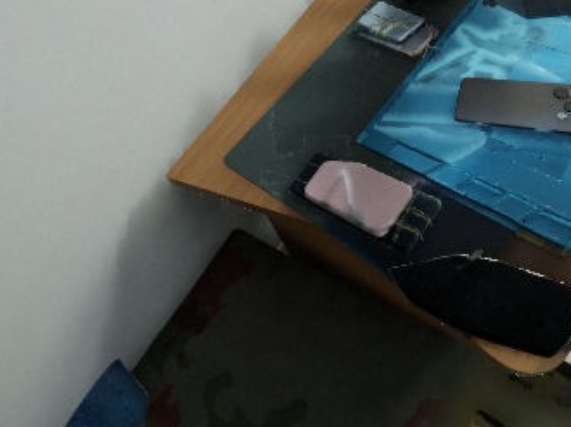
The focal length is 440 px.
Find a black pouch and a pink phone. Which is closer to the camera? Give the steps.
Black pouch: at (490, 293), depth: about 48.7 cm
Pink phone: at (383, 201), depth: about 55.9 cm
Compare the depths: 48.7 < 55.9
Closer: black pouch
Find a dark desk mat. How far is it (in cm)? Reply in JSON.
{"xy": [298, 132], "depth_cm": 67.7}
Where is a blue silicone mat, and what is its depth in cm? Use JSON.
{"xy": [532, 168], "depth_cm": 55.3}
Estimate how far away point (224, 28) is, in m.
0.768
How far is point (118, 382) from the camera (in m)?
0.884
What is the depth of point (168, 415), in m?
0.868
